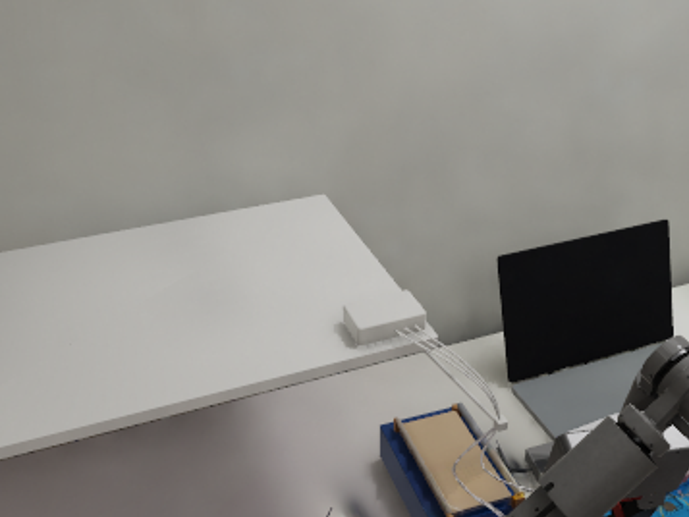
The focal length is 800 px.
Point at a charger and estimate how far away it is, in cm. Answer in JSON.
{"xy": [402, 307], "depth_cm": 119.0}
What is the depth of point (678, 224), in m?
2.033
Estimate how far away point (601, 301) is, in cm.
178.3
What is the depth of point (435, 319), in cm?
187.1
